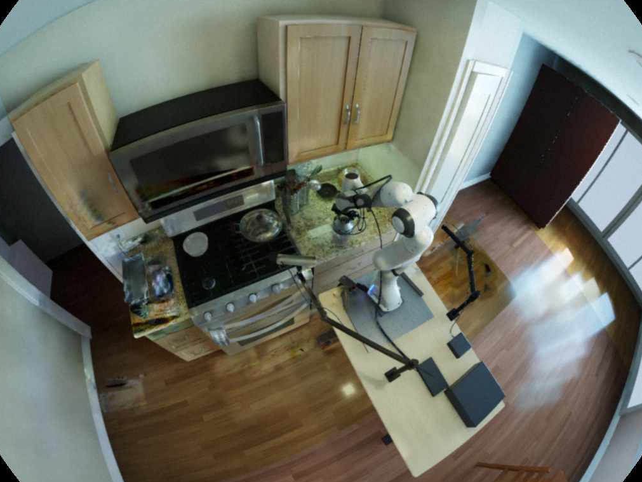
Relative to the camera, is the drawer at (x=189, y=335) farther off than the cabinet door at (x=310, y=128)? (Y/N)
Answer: Y
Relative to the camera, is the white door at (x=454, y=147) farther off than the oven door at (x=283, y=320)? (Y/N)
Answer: N
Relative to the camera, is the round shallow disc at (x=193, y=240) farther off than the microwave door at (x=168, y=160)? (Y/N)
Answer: Y
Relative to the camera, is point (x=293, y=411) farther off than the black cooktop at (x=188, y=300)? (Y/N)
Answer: Y
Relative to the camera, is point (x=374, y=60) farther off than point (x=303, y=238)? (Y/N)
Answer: N
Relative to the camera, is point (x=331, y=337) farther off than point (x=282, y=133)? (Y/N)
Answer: Y
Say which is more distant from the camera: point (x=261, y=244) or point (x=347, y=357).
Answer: point (x=347, y=357)
